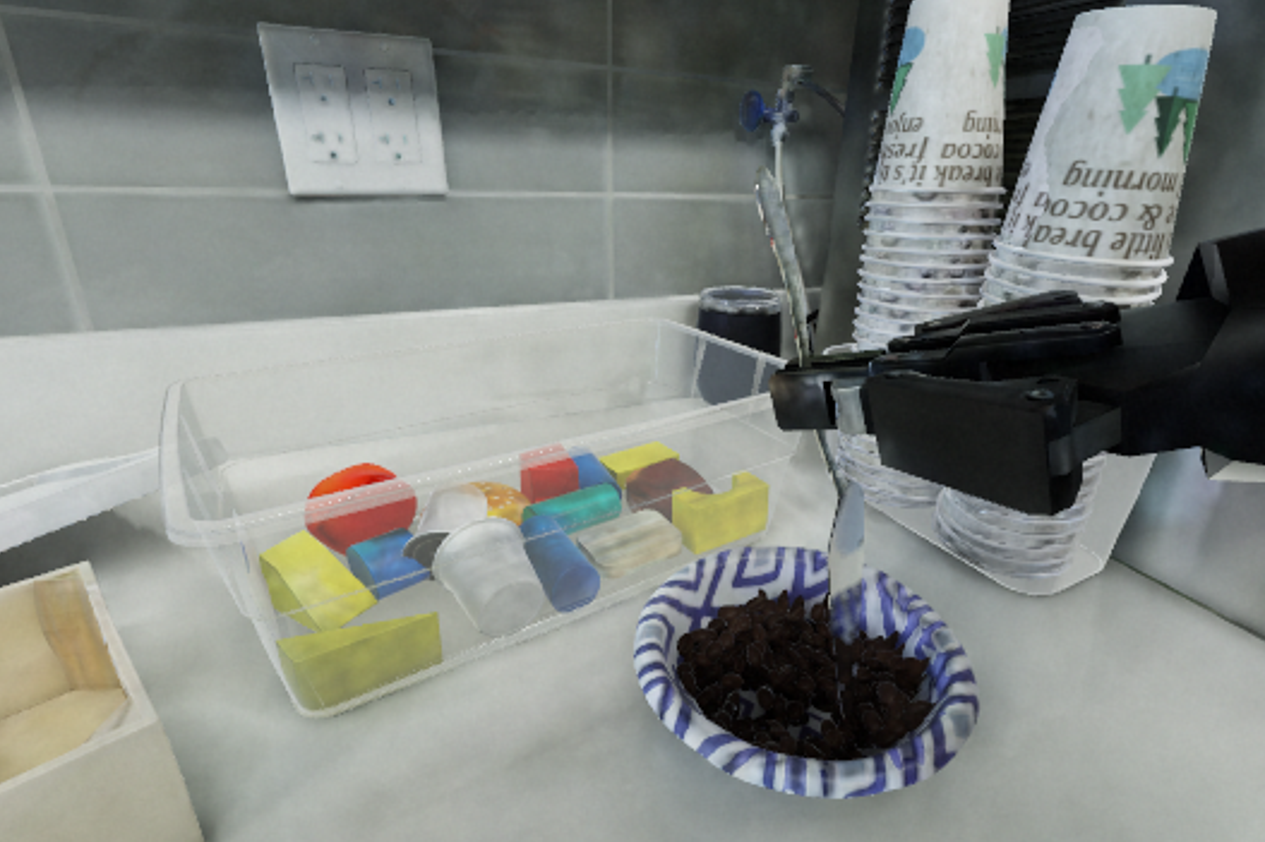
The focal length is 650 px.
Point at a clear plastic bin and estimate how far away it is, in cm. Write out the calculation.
Position in the image: (673, 428)
Edges: (209, 552), (784, 474)
Span in the image = √((784 − 209)² + (552 − 474)²) = 580 px
Physical span ≈ 29.0 cm
Depth = focal length × physical span / span in the image = 650 × 29.0 / 580 = 32.5 cm
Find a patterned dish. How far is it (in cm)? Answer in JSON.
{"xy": [788, 564], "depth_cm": 35.6}
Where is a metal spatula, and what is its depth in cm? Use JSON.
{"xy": [853, 540], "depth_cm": 25.9}
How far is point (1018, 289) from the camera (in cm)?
35.0
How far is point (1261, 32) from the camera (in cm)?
33.0
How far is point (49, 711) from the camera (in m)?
0.28
